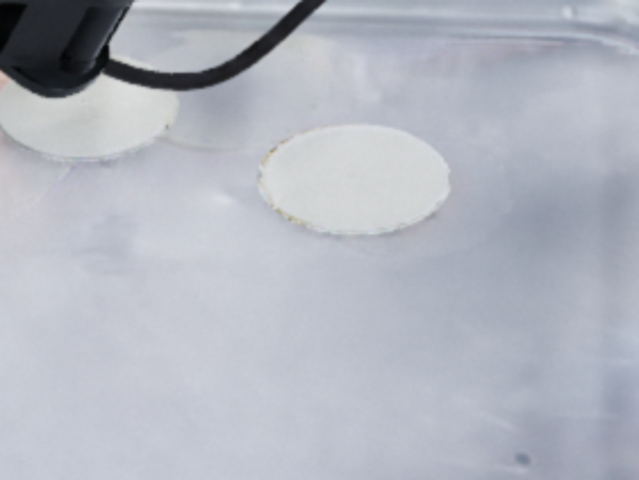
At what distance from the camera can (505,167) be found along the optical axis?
2.734 ft

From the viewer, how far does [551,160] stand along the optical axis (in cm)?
83.6

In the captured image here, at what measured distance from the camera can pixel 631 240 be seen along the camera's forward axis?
0.81 meters

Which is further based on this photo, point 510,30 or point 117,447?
point 510,30

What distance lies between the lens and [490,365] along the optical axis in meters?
0.77

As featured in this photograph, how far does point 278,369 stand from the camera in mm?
771

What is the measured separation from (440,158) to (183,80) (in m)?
0.23

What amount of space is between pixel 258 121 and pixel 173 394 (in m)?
0.11

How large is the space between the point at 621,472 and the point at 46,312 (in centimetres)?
14.1

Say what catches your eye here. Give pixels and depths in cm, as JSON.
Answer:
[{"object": "cream dough wrapper", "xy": [346, 171], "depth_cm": 82.8}]

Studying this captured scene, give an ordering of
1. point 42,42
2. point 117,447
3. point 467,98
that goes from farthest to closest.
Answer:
point 467,98
point 117,447
point 42,42

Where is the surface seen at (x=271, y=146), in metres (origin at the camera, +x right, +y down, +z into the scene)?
(-0.012, -0.023, 0.840)

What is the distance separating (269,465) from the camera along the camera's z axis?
0.74 metres

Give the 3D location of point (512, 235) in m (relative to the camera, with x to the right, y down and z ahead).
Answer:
(0.046, -0.001, 0.811)

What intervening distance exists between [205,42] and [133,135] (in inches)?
1.86

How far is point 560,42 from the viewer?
2.876ft

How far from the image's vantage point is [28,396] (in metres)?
0.76

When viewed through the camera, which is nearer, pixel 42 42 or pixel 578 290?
pixel 42 42
